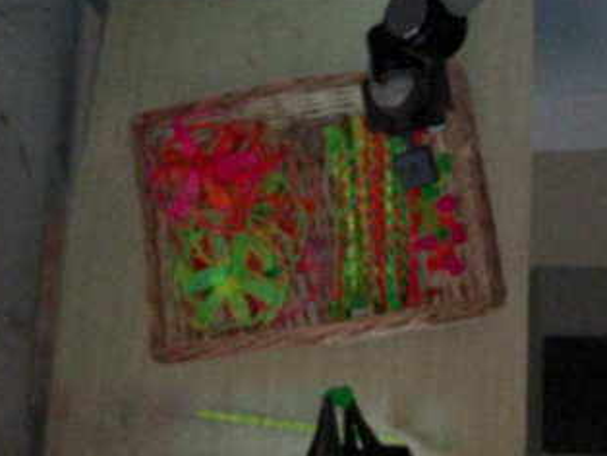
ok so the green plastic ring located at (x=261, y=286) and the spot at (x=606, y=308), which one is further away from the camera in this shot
The spot at (x=606, y=308).
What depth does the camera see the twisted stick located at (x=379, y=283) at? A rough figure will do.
110 cm.
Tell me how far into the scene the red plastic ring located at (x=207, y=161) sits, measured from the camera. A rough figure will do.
110 cm.
